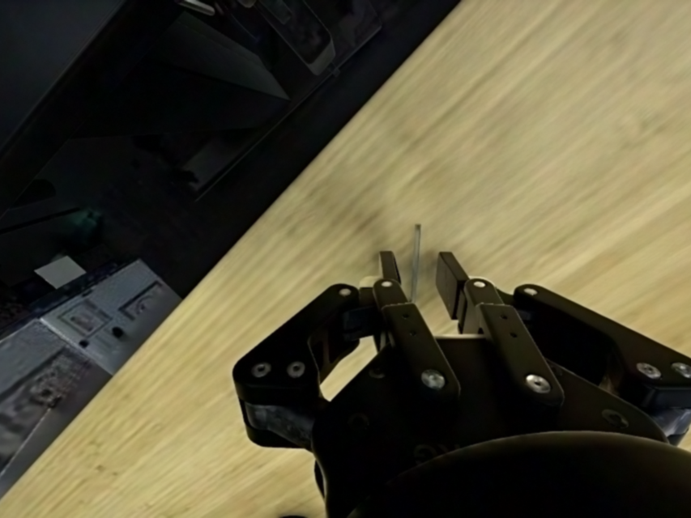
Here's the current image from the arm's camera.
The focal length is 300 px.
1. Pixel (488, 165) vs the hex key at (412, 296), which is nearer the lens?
Pixel (488, 165)
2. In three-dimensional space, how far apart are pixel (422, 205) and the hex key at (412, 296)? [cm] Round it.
6 cm
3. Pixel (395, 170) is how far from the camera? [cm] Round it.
16 cm
